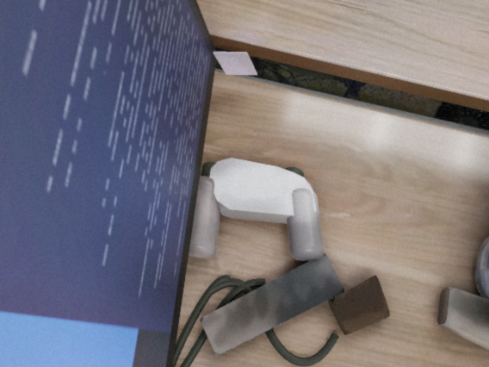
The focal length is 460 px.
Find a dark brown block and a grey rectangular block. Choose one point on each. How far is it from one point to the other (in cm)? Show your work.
Dark brown block: at (362, 309), depth ≈ 49.7 cm
Grey rectangular block: at (240, 313), depth ≈ 49.5 cm
Offset across the image ≈ 13.1 cm
Depth offset = 49.7 − 49.5 = 0.2 cm
Total distance = √(offset across the image² + depth offset²) = √(13.1² + 0.2²) = 13.1 cm
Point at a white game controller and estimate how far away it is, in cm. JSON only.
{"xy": [289, 203], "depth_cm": 51.0}
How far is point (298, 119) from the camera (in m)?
0.57
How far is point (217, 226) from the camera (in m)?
0.51
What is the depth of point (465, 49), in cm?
56.1
